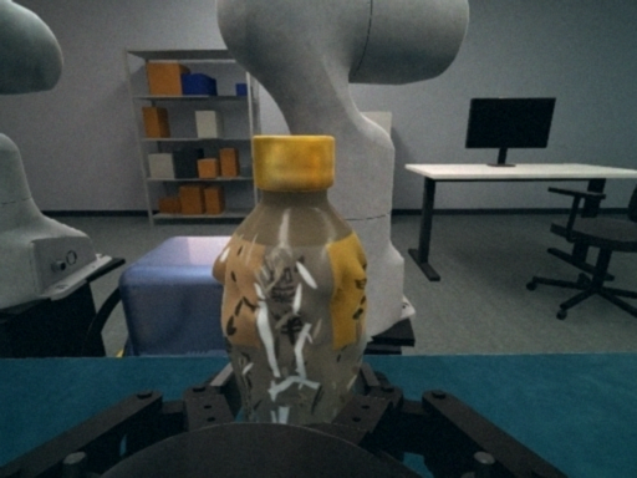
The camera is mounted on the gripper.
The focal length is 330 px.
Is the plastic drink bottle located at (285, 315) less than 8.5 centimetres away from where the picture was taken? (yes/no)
no
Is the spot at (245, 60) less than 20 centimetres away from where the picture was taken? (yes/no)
no
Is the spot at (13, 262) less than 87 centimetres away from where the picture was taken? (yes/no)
yes
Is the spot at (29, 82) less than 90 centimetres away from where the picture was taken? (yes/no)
yes
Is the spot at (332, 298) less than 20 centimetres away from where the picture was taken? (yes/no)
yes
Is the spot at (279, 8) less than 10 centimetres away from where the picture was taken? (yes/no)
no
